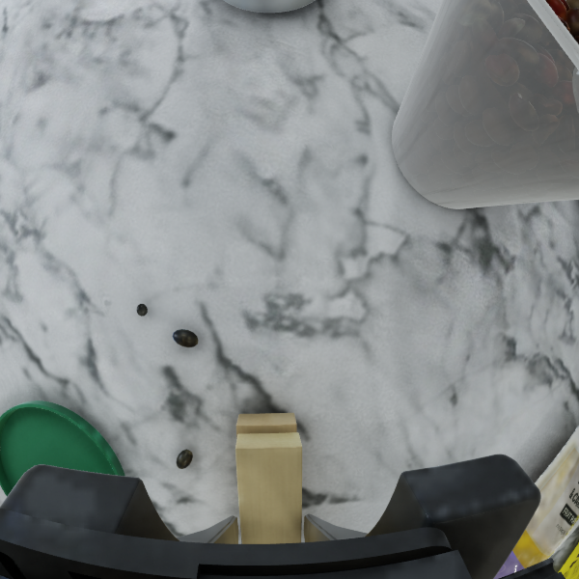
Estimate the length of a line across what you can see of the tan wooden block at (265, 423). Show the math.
Actual size ~ 2.5 cm
Endpoints: (236, 426), (296, 420)
Apparent size = sqrt((296 - 236)**2 + (426 - 420)**2) = 60 px
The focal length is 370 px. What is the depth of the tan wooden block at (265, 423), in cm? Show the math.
Distance from the camera = focal length * actual size / apparent size = 370 * 2.5 / 60 = 15.4 cm
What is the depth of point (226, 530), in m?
0.103
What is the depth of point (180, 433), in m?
0.160
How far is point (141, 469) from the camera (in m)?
0.161
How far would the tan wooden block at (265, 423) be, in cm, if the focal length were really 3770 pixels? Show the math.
Distance from the camera = focal length * actual size / apparent size = 3770 * 2.5 / 60 = 157.1 cm
